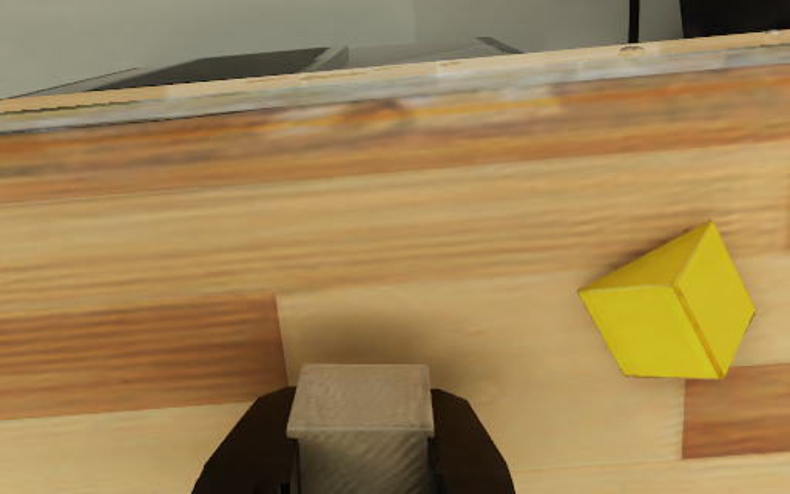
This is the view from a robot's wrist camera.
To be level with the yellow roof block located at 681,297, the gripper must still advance 0.7 cm.
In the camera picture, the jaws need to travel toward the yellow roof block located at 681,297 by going up.
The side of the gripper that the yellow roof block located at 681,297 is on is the right.
